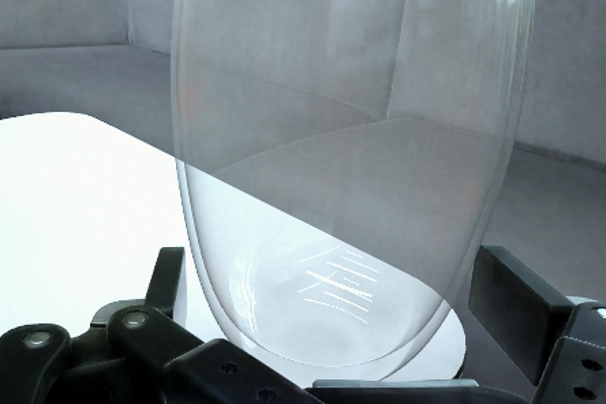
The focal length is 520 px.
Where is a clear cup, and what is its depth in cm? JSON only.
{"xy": [324, 249], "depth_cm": 11.1}
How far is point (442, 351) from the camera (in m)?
0.173
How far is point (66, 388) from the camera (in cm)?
10.2
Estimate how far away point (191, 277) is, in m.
0.211
